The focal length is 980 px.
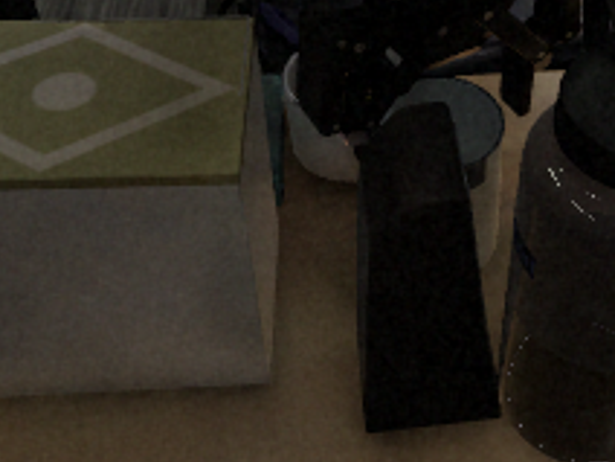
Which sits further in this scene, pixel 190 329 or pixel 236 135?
pixel 190 329

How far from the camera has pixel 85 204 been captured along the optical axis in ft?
1.396

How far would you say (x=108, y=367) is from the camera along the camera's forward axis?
1.687 feet

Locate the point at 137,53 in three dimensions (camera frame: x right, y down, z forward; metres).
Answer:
(-0.077, -0.082, 0.467)

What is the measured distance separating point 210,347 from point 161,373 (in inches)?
1.35

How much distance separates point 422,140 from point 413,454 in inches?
6.84

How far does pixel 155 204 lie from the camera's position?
0.424 m

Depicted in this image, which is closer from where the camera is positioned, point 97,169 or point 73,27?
point 97,169

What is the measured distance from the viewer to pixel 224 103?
1.440 ft

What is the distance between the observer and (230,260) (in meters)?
0.450

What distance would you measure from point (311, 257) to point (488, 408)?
14.7 centimetres

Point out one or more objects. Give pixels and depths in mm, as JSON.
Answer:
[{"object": "black wedge-shaped block", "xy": [422, 251], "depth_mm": 394}, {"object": "white box", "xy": [39, 268], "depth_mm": 457}]

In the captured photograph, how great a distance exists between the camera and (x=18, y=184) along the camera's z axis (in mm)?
416

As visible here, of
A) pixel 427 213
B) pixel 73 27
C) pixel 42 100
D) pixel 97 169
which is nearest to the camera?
pixel 427 213

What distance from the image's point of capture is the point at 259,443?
0.503 meters

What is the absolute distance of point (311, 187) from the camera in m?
0.617

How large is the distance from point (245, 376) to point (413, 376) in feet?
0.323

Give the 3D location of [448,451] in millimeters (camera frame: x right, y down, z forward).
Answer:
(70, 109, 488)
